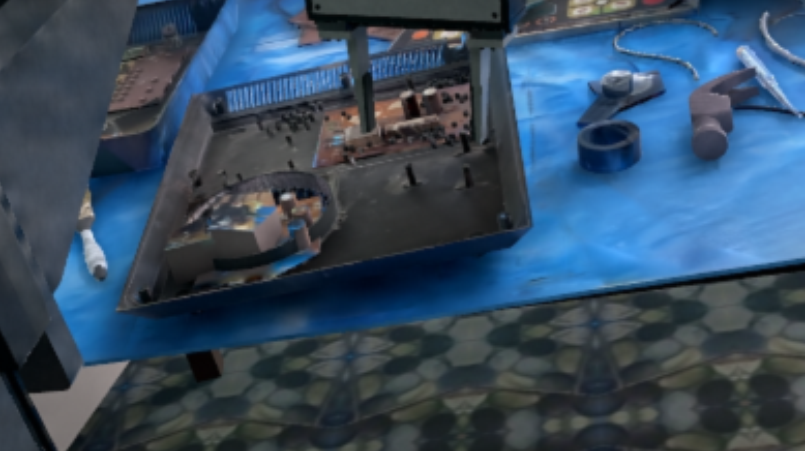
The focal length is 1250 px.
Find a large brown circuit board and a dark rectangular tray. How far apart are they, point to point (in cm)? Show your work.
Large brown circuit board: at (408, 114), depth ≈ 109.4 cm
Dark rectangular tray: at (272, 145), depth ≈ 113.4 cm
Gap in the image plane ≈ 12.6 cm
Depth gap = 113.4 - 109.4 = 4.0 cm
Straight-line distance = sqrt(gap in the image plane^2 + depth gap^2) = sqrt(12.6^2 + 4.0^2) = 13.2 cm
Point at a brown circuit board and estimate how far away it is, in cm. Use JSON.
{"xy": [239, 222], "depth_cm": 94.6}
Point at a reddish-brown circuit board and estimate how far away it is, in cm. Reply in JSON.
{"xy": [156, 73], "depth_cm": 136.5}
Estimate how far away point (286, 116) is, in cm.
116.1
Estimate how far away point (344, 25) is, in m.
0.90
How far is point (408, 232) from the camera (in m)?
0.94
